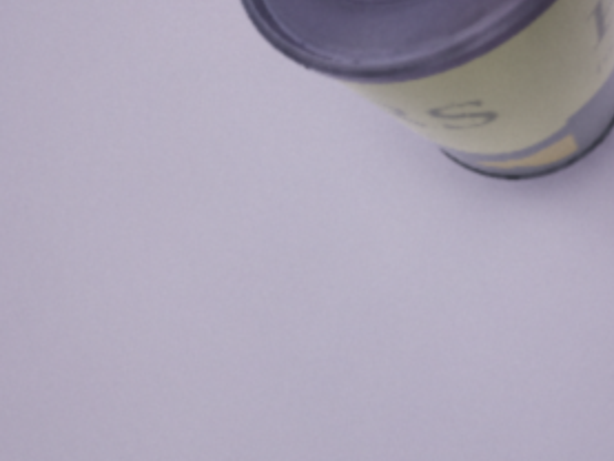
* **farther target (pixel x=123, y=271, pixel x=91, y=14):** pixel x=91, y=14
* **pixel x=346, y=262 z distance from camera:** 0.12m
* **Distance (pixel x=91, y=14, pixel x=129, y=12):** 0.02m
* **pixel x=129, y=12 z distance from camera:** 0.17m
